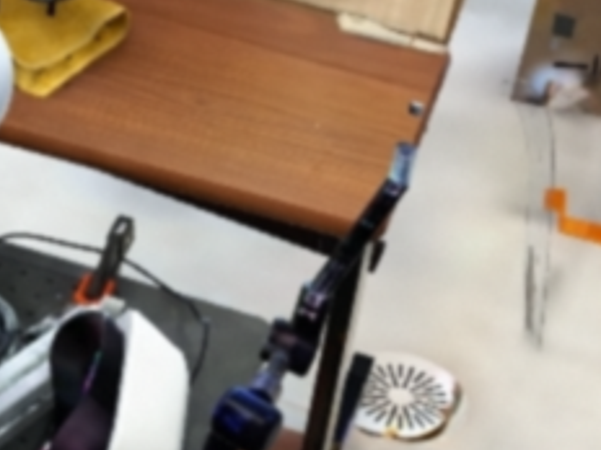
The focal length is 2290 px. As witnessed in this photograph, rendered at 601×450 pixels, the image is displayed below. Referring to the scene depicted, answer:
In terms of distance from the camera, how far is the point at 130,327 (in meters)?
1.80

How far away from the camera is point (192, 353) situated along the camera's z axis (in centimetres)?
203.1

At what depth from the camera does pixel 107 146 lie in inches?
85.80

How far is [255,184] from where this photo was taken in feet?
7.10

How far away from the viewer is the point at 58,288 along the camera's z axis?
6.742 feet

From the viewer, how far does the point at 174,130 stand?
2.21 metres

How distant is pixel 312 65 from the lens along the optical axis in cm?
233.4

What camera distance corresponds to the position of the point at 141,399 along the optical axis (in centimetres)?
175.0

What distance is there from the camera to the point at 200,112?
7.361 ft
